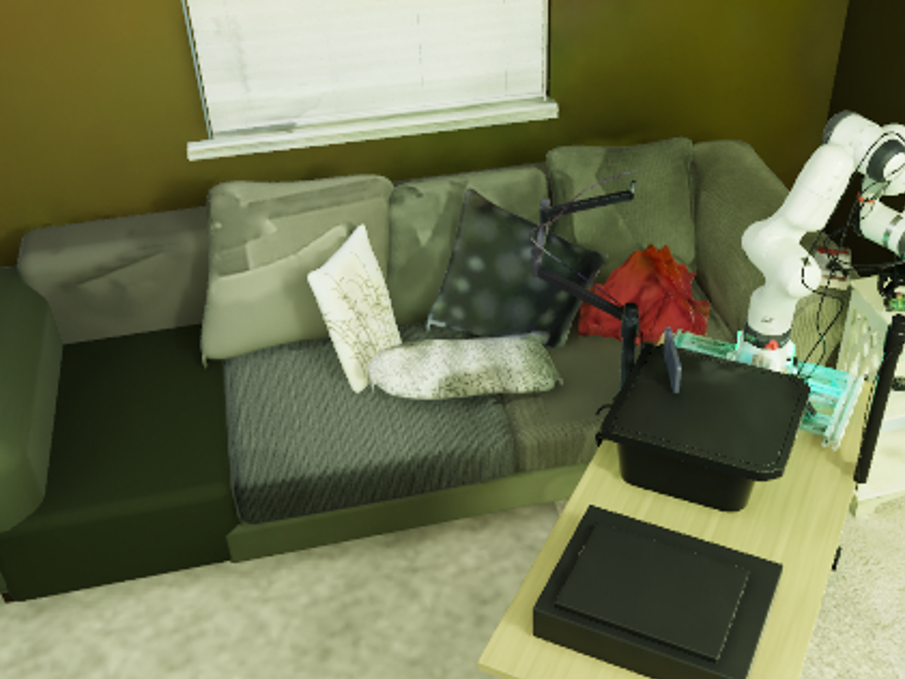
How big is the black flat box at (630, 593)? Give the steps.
Actual span ≈ 44.2 cm
Edge pixels: (554, 568), (762, 637)
Apparent span = √((762 - 554)² + (637 - 568)²) = 219 px
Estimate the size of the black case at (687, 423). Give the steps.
Actual span ≈ 41.5 cm
Edge pixels: (612, 402), (790, 452)
Apparent span = √((790 - 612)² + (452 - 402)²) = 185 px
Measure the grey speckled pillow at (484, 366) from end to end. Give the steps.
Actual span ≈ 57.9 cm
Edge pixels: (368, 372), (554, 364)
Apparent span = √((554 - 368)² + (372 - 364)²) = 186 px
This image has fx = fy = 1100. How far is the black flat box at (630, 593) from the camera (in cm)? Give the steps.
Depth = focal length × actual span / apparent span = 1100 × 44.2 / 219 = 222.0 cm
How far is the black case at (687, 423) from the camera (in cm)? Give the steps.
Depth = focal length × actual span / apparent span = 1100 × 41.5 / 185 = 246.8 cm
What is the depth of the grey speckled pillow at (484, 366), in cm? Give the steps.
Depth = focal length × actual span / apparent span = 1100 × 57.9 / 186 = 342.4 cm
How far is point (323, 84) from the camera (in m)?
3.704
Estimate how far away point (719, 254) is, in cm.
370.5
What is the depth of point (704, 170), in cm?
389.5
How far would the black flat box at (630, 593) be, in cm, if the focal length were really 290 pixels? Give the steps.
Depth = focal length × actual span / apparent span = 290 × 44.2 / 219 = 58.5 cm
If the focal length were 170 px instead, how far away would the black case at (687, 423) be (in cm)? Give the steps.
Depth = focal length × actual span / apparent span = 170 × 41.5 / 185 = 38.1 cm
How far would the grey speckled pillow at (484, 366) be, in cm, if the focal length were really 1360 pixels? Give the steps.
Depth = focal length × actual span / apparent span = 1360 × 57.9 / 186 = 423.4 cm
